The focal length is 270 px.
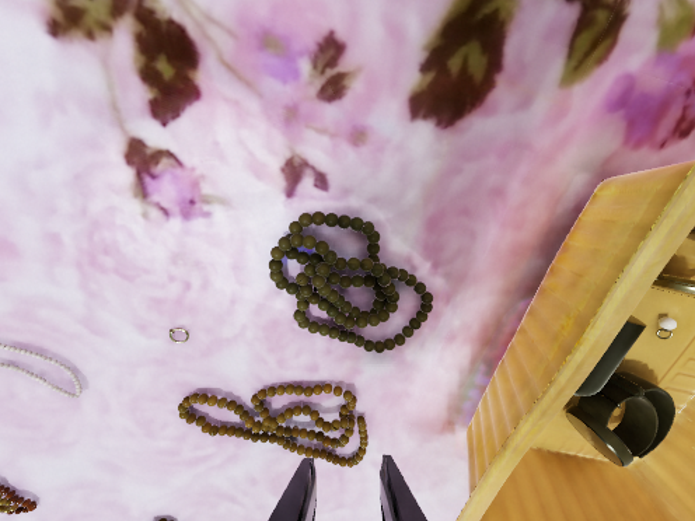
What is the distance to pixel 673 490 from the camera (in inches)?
8.55

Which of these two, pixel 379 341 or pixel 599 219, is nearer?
pixel 599 219

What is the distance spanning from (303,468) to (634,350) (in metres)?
0.244

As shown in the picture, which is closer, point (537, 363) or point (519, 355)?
point (537, 363)

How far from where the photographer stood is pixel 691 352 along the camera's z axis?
0.642ft

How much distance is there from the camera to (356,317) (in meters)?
0.182

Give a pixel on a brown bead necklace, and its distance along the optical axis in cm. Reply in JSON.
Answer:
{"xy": [276, 429], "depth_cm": 22.1}

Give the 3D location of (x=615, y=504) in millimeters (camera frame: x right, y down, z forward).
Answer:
(207, 187, 213)

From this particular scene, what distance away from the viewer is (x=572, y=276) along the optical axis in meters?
0.152

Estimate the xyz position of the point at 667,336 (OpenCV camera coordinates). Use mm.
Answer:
(219, 51, 184)

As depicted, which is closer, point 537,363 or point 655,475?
point 537,363

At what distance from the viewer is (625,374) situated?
0.195m

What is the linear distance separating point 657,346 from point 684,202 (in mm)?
166

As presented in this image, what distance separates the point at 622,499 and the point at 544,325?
0.183 metres

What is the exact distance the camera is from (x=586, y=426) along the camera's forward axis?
0.633ft

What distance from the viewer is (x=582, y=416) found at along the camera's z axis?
195 mm

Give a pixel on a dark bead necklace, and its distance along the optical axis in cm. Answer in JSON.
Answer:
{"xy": [376, 317], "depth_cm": 18.0}

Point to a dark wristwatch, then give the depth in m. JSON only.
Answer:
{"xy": [631, 388], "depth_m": 0.183}

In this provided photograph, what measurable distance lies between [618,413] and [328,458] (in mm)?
239

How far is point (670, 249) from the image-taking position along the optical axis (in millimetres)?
100
